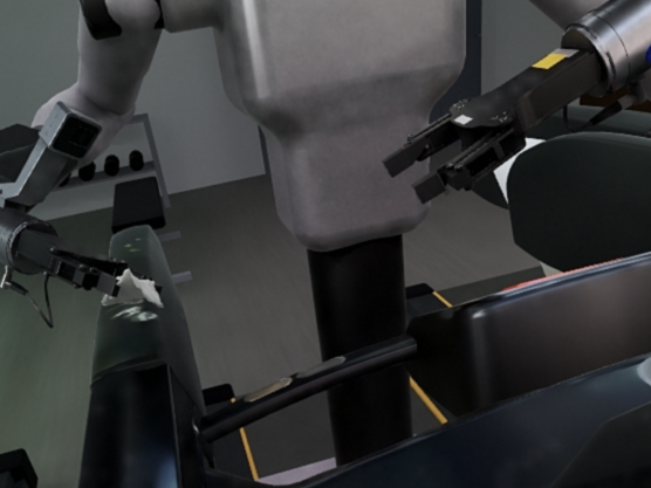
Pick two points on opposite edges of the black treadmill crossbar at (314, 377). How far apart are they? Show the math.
Real size: about 21.7 cm
Edges: (199, 436), (401, 334)
Apparent size = sqrt((401 - 199)^2 + (436 - 334)^2) = 226 px
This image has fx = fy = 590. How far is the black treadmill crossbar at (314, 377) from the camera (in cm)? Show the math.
Depth = focal length * real size / apparent size = 590 * 21.7 / 226 = 56.7 cm
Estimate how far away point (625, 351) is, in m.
0.445
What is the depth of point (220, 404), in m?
2.024
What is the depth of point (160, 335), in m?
0.602
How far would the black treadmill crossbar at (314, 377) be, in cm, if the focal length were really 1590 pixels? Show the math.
Depth = focal length * real size / apparent size = 1590 * 21.7 / 226 = 152.7 cm
